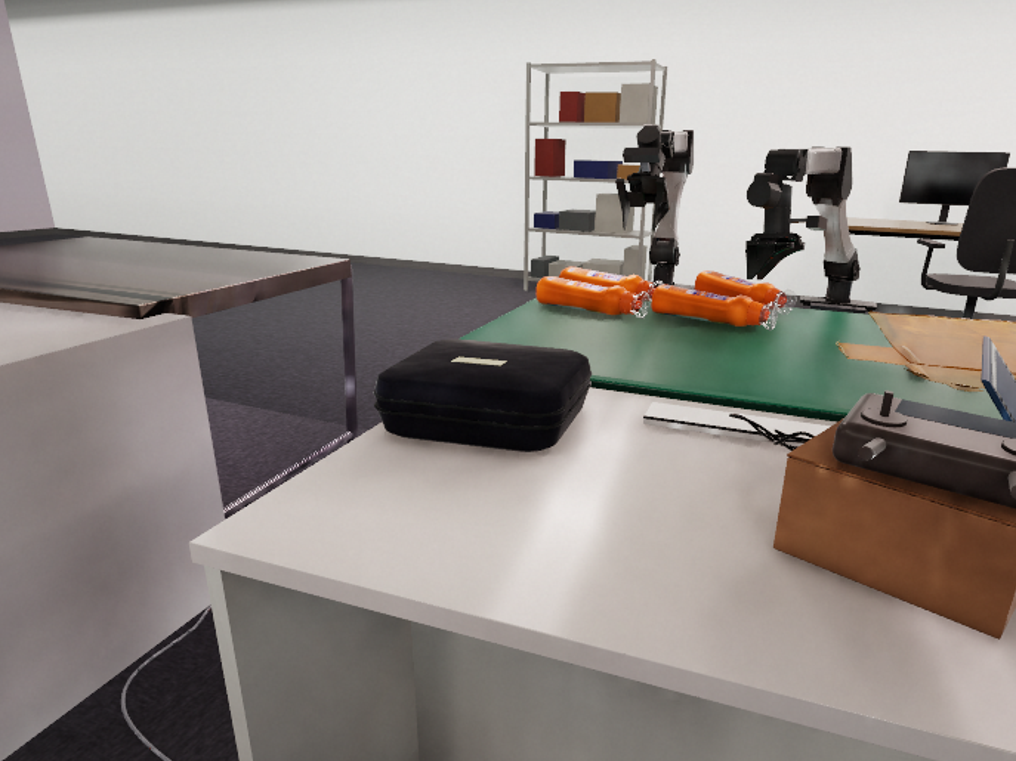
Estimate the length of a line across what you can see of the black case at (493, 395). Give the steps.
Actual span ~ 29.5 cm
Edge pixels: (375, 384), (583, 404)
Span in the image = sqrt((583 - 375)**2 + (404 - 384)**2) = 209 px
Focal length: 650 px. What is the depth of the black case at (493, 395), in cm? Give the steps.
Depth = focal length * actual span / span in the image = 650 * 29.5 / 209 = 91.7 cm
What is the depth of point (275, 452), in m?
2.510
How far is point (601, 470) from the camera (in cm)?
84.1
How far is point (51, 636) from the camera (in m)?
1.291
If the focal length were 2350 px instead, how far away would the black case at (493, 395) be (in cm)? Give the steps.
Depth = focal length * actual span / span in the image = 2350 * 29.5 / 209 = 331.7 cm
